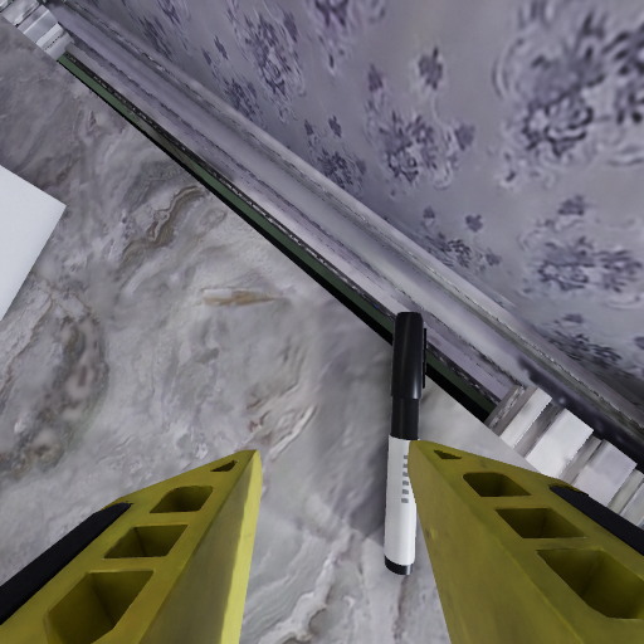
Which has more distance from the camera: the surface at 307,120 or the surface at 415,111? the surface at 307,120
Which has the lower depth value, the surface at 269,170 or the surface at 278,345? the surface at 278,345
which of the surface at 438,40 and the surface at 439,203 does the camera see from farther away the surface at 439,203
